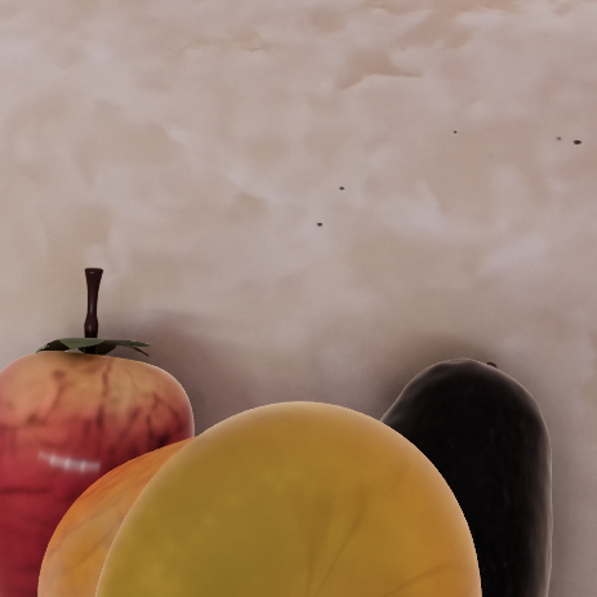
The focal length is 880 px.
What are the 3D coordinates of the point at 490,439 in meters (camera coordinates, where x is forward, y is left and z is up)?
(0.193, -0.042, -0.031)

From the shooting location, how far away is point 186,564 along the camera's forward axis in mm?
76

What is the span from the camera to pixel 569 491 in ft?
0.757

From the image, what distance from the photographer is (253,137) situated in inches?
10.79

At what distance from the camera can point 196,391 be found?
0.239m

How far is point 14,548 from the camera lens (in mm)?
191

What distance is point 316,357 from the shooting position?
24.4 cm

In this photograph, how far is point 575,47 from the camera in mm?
291

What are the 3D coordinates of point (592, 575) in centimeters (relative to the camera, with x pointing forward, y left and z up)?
(22.2, -7.3, -6.9)

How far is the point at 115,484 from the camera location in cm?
14.4

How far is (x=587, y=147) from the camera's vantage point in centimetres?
27.5

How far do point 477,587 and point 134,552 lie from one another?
3.7 cm

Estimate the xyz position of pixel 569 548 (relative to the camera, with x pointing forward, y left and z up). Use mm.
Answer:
(225, -68, -63)

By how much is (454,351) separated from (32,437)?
0.117 meters
